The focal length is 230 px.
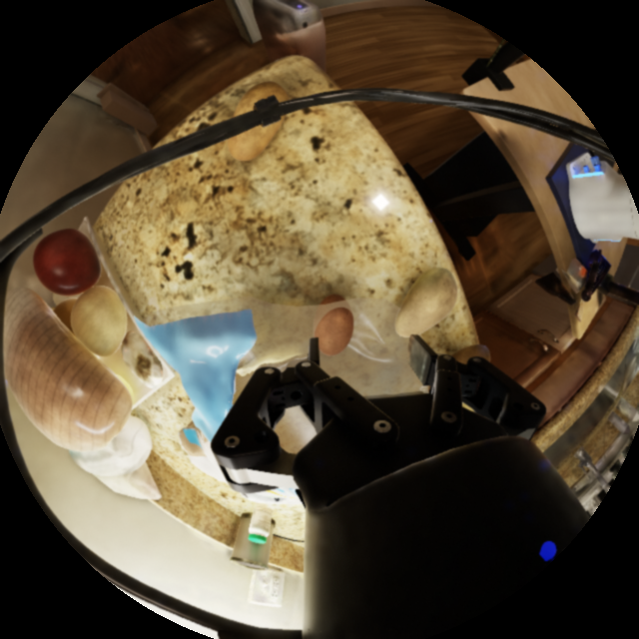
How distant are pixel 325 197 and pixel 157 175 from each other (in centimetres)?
21.6

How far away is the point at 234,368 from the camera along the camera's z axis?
0.555 ft

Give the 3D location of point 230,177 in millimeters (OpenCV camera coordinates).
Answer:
(-97, -154, 205)

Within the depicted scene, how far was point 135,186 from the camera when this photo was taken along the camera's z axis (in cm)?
20.1

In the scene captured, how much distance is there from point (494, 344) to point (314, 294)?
3.159ft

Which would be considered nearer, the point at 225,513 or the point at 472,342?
the point at 472,342

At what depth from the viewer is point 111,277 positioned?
0.211m

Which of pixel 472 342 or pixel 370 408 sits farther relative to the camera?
pixel 472 342

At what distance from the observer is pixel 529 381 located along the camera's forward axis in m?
0.546

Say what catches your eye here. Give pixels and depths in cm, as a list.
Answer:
- small reddish-brown potato (333, 327): 21.6 cm
- pale yellow oval vegetable (105, 313): 19.0 cm
- dark red rounded produce (65, 273): 15.0 cm

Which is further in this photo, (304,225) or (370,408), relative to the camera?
(304,225)

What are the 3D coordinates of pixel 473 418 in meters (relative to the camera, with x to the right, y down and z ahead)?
(0.061, 0.039, 0.072)

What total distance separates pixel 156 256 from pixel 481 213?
0.933 metres

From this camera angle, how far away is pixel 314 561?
3.0cm

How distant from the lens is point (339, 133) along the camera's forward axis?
0.189 metres

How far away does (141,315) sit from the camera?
25.6 centimetres

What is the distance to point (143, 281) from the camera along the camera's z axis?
0.792 ft

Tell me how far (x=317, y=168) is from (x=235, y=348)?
0.191m
